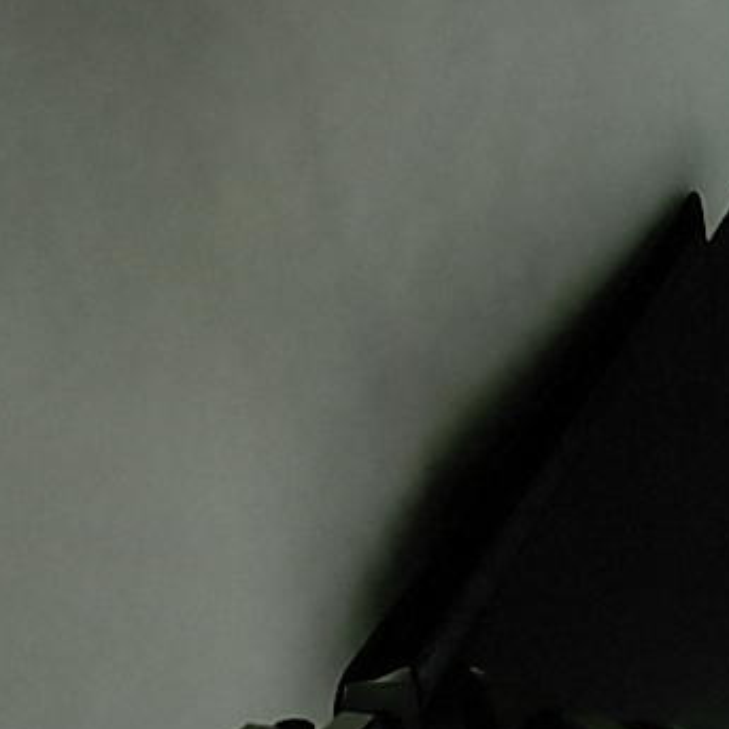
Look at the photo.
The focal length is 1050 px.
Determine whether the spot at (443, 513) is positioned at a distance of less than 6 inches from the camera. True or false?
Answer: false
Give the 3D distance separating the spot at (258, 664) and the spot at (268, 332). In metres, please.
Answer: I'd say 0.070 metres.
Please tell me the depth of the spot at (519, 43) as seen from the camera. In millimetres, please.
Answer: That's 325 millimetres.
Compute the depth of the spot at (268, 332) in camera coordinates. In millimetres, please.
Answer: I'd say 229 millimetres.
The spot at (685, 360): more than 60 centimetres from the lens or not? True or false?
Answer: false
